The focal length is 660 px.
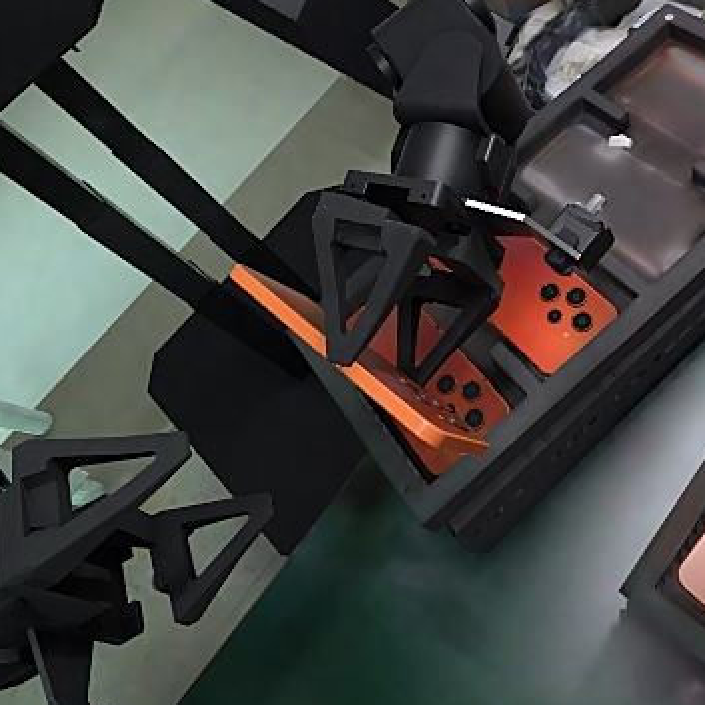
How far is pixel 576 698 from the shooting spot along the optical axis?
21.18 inches

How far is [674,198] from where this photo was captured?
0.519m

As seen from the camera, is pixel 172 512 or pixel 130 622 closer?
pixel 130 622

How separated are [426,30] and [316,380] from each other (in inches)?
38.69

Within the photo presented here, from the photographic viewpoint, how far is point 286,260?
57.76 inches

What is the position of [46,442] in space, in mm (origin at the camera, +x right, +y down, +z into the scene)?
(-144, 40, 353)

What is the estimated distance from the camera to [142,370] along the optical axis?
185.7 centimetres

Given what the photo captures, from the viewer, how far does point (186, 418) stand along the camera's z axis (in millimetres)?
1420

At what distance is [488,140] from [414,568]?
41.0 centimetres

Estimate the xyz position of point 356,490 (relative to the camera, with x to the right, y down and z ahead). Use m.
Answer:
(0.008, 0.129, 0.675)

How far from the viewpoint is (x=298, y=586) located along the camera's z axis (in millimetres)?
667

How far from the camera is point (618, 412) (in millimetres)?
556

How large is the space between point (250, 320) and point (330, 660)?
0.620 meters

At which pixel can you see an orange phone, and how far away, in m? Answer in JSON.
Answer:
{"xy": [408, 406], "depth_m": 0.319}

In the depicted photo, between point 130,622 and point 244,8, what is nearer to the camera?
point 130,622

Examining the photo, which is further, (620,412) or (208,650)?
(208,650)

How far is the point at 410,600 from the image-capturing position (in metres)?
0.618

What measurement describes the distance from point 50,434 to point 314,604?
1.451 m
